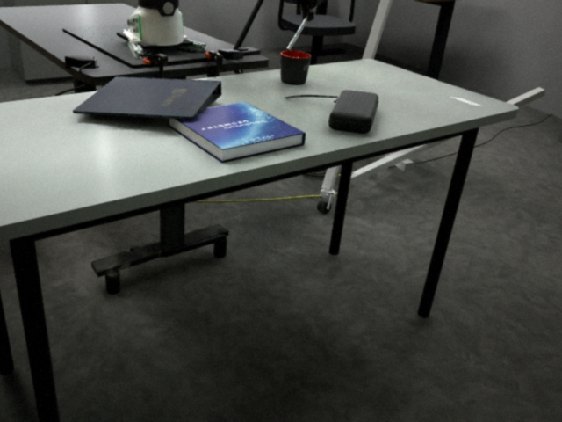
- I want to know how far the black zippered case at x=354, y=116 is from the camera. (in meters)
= 1.34
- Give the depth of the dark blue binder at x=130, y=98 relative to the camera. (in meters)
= 1.34
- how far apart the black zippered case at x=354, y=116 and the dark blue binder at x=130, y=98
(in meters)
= 0.53
